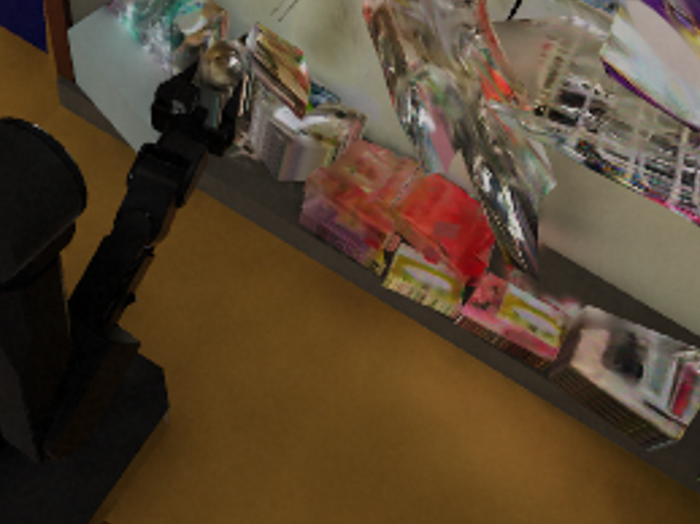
> From where this photo was taken, how far away is the surface at [250, 139] (m)? Format: JSON
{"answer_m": 2.19}
> What is the Euclidean distance between the surface at [614, 379] and the surface at [450, 82] (m)? Format: JSON
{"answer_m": 0.91}
> Tell me the distance from the viewpoint to the surface at [455, 68]. I need it in m. Format: JSON
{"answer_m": 1.48}
> Does the surface at [506, 190] fall at a range of less than 2 m from the camera? Format: JSON
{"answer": true}
> Compare the surface at [450, 82] with the surface at [614, 379]: which one is closer to the camera? Format: JSON
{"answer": "surface at [450, 82]"}
> Judge whether the surface at [98, 341] lies more than 0.4 m away from the camera. Format: JSON
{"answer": true}
